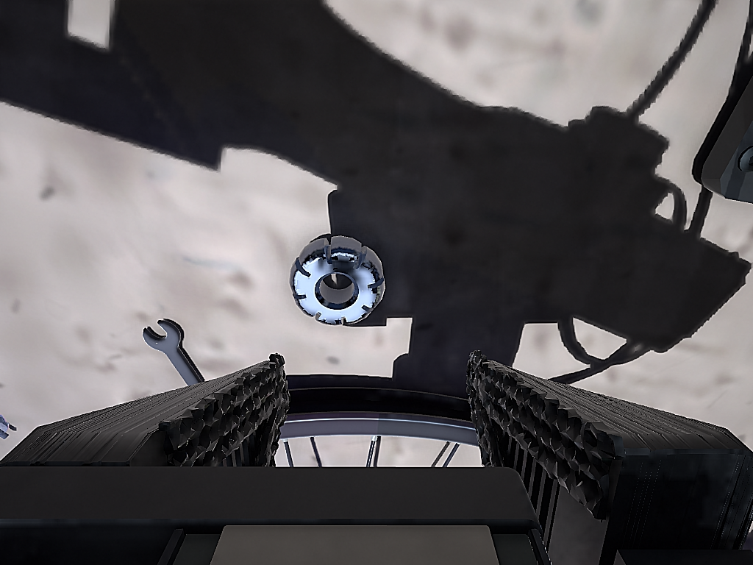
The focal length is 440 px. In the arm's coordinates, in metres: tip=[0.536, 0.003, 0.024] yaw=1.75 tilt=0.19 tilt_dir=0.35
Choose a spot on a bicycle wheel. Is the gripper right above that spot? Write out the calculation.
Bicycle wheel: at (432, 416)
Where the gripper would land: (374, 293)
Offset right in the image ≈ 0.027 m
Offset up in the image ≈ -0.064 m
Image right, in the arm's axes = (cos(yaw), sin(yaw)) = (cos(1.75), sin(1.75)) = (-0.178, 0.984)
Image up, in the arm's axes = (-sin(yaw), cos(yaw)) = (-0.984, -0.178)
Move = offset right × image right + offset up × image up = 0.027 × (-0.178, 0.984) + (-0.064) × (-0.984, -0.178) = (0.058, 0.038) m
Goal = tip + move = (0.536, 0.003) + (0.058, 0.038) = (0.594, 0.041) m
Length of the move = √(0.058² + 0.038²) = 0.069 m
Lined up (within 0.02 m)? 0.069 ≥ 0.02, so no
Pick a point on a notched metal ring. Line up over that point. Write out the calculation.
Notched metal ring: at (364, 260)
Where the gripper would land: (374, 293)
Offset right in the image ≈ -0.004 m
Offset up in the image ≈ 0.015 m
Image right, in the arm's axes = (cos(yaw), sin(yaw)) = (cos(1.75), sin(1.75)) = (-0.178, 0.984)
Image up, in the arm's axes = (-sin(yaw), cos(yaw)) = (-0.984, -0.178)
Move = offset right × image right + offset up × image up = -0.004 × (-0.178, 0.984) + 0.015 × (-0.984, -0.178) = (-0.014, -0.007) m
Goal = tip + move = (0.536, 0.003) + (-0.014, -0.007) = (0.522, -0.004) m
Length of the move = √((-0.014)² + (-0.007)²) = 0.016 m
Already lined up (within 0.02 m)? 0.016 < 0.02, so yes
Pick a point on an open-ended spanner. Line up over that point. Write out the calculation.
Open-ended spanner: at (179, 362)
Where the gripper would land: (374, 293)
Offset right in the image ≈ -0.093 m
Offset up in the image ≈ -0.043 m
Image right, in the arm's axes = (cos(yaw), sin(yaw)) = (cos(1.75), sin(1.75)) = (-0.178, 0.984)
Image up, in the arm's axes = (-sin(yaw), cos(yaw)) = (-0.984, -0.178)
Move = offset right × image right + offset up × image up = -0.093 × (-0.178, 0.984) + (-0.043) × (-0.984, -0.178) = (0.059, -0.084) m
Goal = tip + move = (0.536, 0.003) + (0.059, -0.084) = (0.595, -0.081) m
Length of the move = √(0.059² + (-0.084)²) = 0.103 m
Already lined up (within 0.02 m)? 0.103 ≥ 0.02, so no
